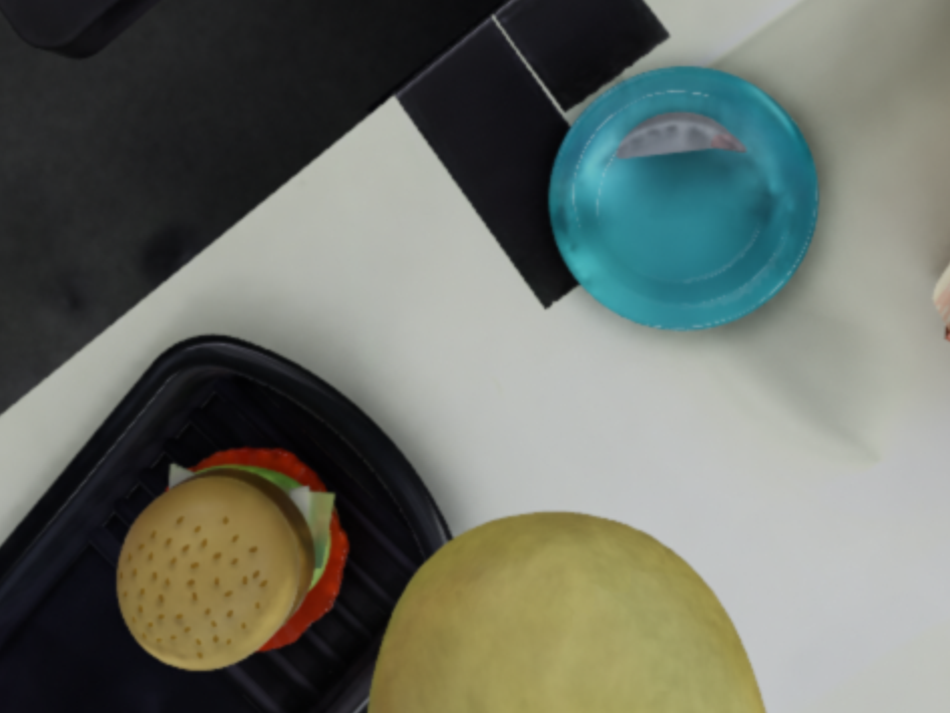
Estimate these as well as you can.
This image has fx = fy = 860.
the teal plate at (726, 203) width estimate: 0.099 m
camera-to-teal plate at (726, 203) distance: 0.327 m
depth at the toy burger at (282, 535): 0.303 m
